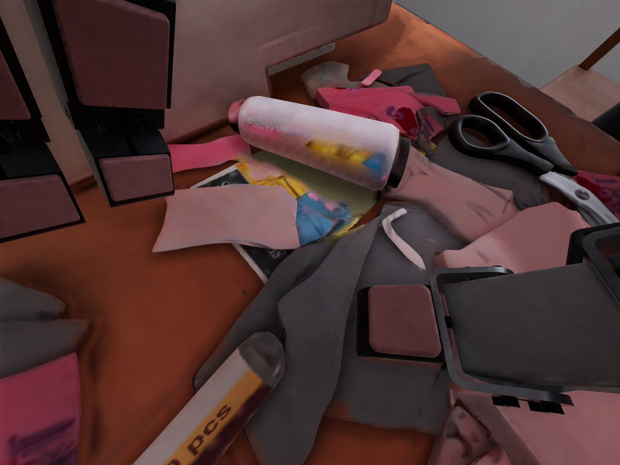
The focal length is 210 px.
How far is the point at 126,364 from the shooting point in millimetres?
109

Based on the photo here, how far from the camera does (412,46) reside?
0.24 m

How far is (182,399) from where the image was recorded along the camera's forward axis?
0.10 metres

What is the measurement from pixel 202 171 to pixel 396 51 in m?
0.25

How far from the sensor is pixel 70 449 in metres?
0.09

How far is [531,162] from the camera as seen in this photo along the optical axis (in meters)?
0.16

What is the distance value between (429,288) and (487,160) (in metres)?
0.16

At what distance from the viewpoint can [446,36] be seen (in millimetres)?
255

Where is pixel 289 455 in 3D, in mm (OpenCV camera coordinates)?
(-8, 91, 87)

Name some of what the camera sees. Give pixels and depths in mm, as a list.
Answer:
- black handled scissors (510, 143): 168 mm
- small bright pink strip (208, 150): 160 mm
- clear needle tube (244, 386): 85 mm
- large white thread spool (351, 139): 120 mm

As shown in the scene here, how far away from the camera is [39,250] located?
0.425 feet

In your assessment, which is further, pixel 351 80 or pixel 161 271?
pixel 351 80

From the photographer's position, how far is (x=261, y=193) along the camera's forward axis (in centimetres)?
14.3

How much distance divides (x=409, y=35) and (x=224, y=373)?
0.36m

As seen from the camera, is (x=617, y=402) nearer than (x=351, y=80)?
Yes

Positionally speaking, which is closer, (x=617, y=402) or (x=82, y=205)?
(x=617, y=402)

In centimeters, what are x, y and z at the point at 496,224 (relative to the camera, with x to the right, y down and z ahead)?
(11.9, -0.5, 13.6)

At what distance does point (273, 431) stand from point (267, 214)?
108mm
